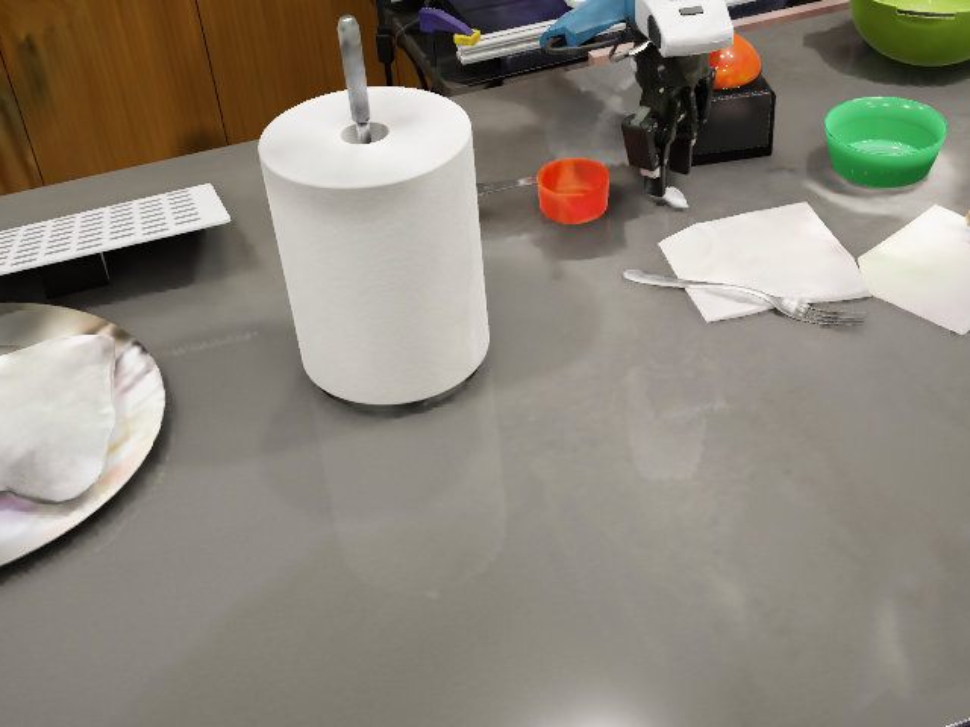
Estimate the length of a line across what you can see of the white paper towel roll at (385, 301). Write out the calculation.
Real size ≈ 21.7 cm
Edges: (365, 144), (399, 404)
Size in the image = √((399 - 365)² + (404 - 144)²) = 262 px
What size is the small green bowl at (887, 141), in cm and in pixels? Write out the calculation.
Real size ≈ 10.9 cm
Edges: (827, 142), (942, 142)
Size in the image = 942 - 827 = 115 px
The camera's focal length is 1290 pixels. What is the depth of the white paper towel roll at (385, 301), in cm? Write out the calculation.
Depth = focal length × real size / size in the image = 1290 × 21.7 / 262 = 106.8 cm
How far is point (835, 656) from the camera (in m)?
0.85
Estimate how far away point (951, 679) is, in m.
0.83
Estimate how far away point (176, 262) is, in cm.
129.1
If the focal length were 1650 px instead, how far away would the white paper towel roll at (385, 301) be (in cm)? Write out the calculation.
Depth = focal length × real size / size in the image = 1650 × 21.7 / 262 = 136.7 cm
